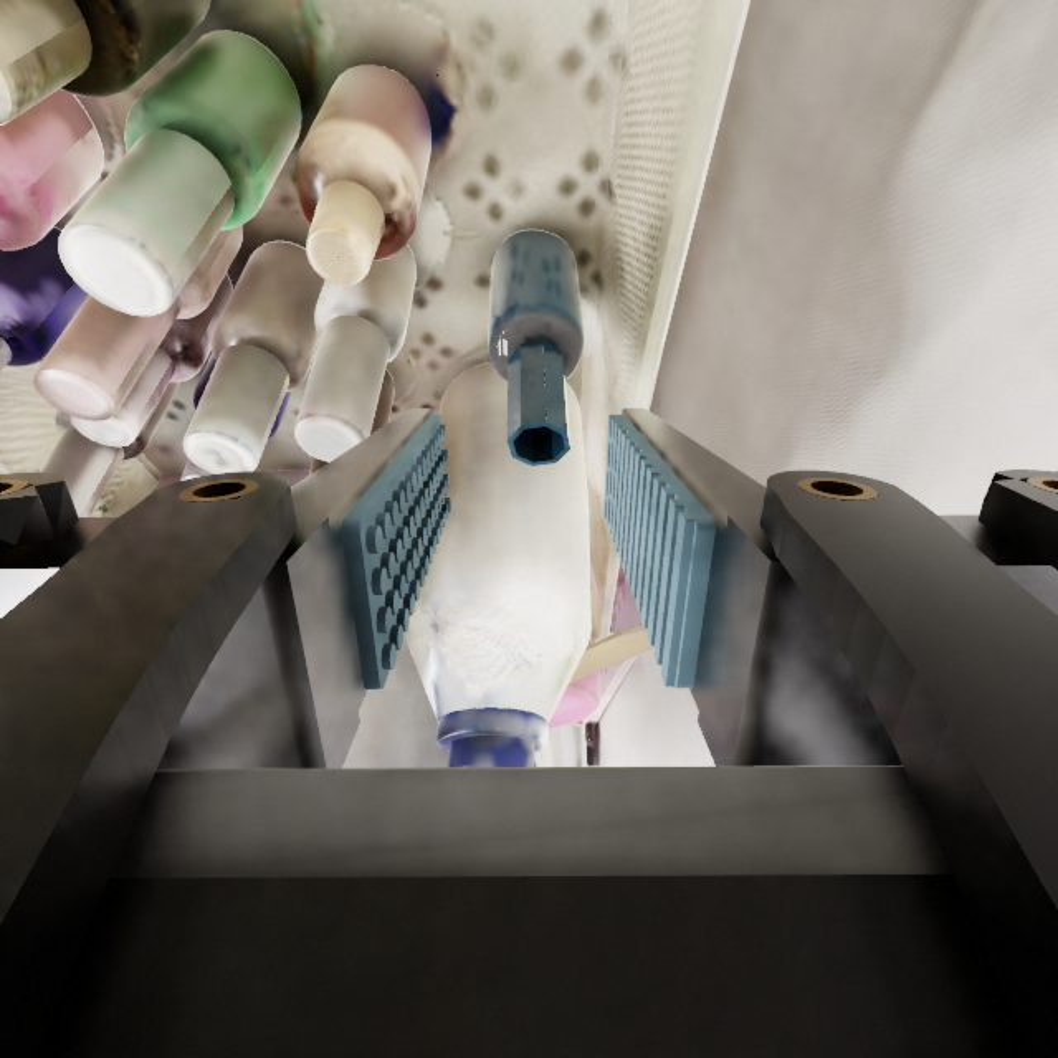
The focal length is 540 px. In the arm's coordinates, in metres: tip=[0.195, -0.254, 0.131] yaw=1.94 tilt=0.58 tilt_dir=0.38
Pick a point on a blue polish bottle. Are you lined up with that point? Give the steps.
Blue polish bottle: at (539, 326)
Where the gripper would land: (524, 223)
Offset right in the image ~ 0.005 m
Offset up in the image ~ -0.005 m
Image right, in the arm's axes = (cos(yaw), sin(yaw)) = (cos(1.94), sin(1.94)) = (-0.361, 0.933)
Image up, in the arm's axes = (-sin(yaw), cos(yaw)) = (-0.933, -0.361)
Move = offset right * image right + offset up * image up = 0.005 * (-0.361, 0.933) + (-0.005) * (-0.933, -0.361) = (0.003, 0.006) m
New position = tip + move = (0.195, -0.254) + (0.003, 0.006) = (0.198, -0.248) m
Distance to move = sqrt(0.003**2 + 0.006**2) = 0.007 m
Lined up (within 0.02 m)? 0.007 < 0.02, so yes
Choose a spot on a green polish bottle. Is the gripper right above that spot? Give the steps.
Green polish bottle: at (255, 116)
Where the gripper would land: (524, 223)
Offset right in the image ~ -0.059 m
Offset up in the image ~ 0.039 m
Image right, in the arm's axes = (cos(yaw), sin(yaw)) = (cos(1.94), sin(1.94)) = (-0.361, 0.933)
Image up, in the arm's axes = (-sin(yaw), cos(yaw)) = (-0.933, -0.361)
Move = offset right * image right + offset up * image up = -0.059 * (-0.361, 0.933) + 0.039 * (-0.933, -0.361) = (-0.015, -0.069) m
New position = tip + move = (0.195, -0.254) + (-0.015, -0.069) = (0.180, -0.323) m
Distance to move = sqrt((-0.015)**2 + (-0.069)**2) = 0.071 m
Lined up (within 0.02 m)? 0.071 >= 0.02, so no
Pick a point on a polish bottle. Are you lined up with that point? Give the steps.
Polish bottle: at (367, 108)
Where the gripper would land: (524, 223)
Offset right in the image ~ -0.034 m
Offset up in the image ~ 0.040 m
Image right, in the arm's axes = (cos(yaw), sin(yaw)) = (cos(1.94), sin(1.94)) = (-0.361, 0.933)
Image up, in the arm's axes = (-sin(yaw), cos(yaw)) = (-0.933, -0.361)
Move = offset right * image right + offset up * image up = -0.034 * (-0.361, 0.933) + 0.040 * (-0.933, -0.361) = (-0.025, -0.046) m
New position = tip + move = (0.195, -0.254) + (-0.025, -0.046) = (0.170, -0.300) m
Distance to move = sqrt((-0.025)**2 + (-0.046)**2) = 0.052 m
Lined up (within 0.02 m)? 0.052 >= 0.02, so no
